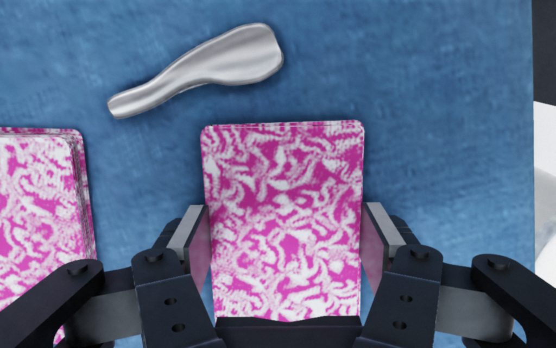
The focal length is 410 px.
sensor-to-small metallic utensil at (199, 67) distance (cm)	13.9
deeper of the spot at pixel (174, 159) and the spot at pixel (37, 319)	spot at pixel (174, 159)
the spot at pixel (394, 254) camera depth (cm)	12.0
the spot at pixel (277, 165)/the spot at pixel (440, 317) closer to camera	spot at pixel (440, 317)
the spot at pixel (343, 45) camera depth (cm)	14.2
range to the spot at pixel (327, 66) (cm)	14.4
